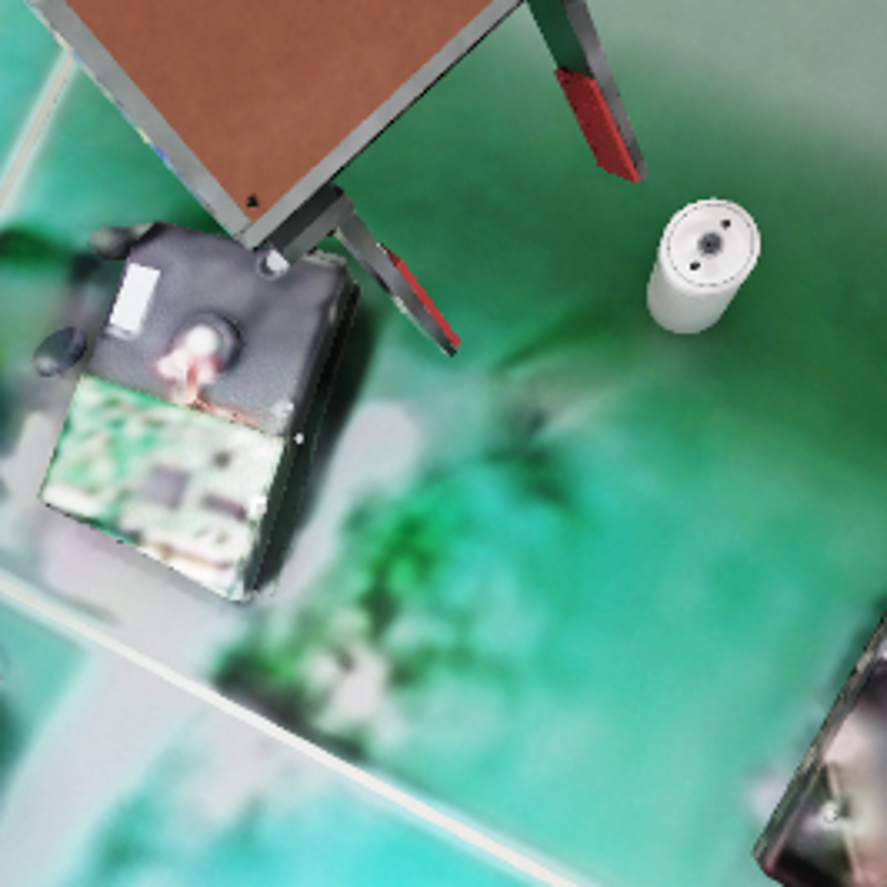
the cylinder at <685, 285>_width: 3 cm
